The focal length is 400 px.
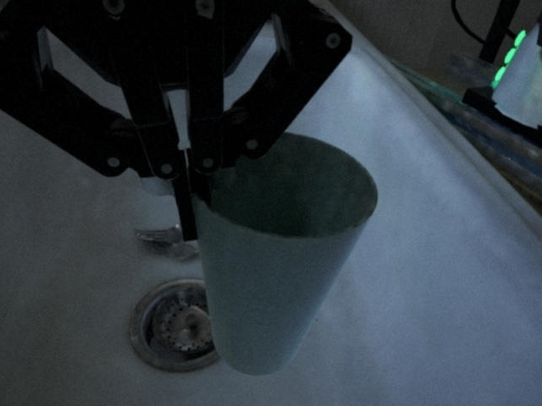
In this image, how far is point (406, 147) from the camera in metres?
0.351

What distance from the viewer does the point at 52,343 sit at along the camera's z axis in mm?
374

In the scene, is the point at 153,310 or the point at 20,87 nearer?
the point at 20,87

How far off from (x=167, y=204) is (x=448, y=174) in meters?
0.381

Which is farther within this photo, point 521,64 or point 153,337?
point 521,64

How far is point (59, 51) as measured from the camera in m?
0.486

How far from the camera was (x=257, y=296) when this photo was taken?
0.587 feet

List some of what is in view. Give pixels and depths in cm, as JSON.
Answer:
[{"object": "fork", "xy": [184, 249], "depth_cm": 49.0}]

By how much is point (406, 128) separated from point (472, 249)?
14.6 cm

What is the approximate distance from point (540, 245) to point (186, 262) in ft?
1.179

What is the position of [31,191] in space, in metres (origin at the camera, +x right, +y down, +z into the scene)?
(-0.267, -0.013, 0.444)

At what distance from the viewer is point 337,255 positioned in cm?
16.9

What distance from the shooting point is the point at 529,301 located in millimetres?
211

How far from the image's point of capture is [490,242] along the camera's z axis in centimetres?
24.5

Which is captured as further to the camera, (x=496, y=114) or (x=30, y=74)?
(x=496, y=114)

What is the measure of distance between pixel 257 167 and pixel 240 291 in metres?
0.077

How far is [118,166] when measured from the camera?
0.148m

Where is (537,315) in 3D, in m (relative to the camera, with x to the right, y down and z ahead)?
(0.137, 0.058, 0.205)
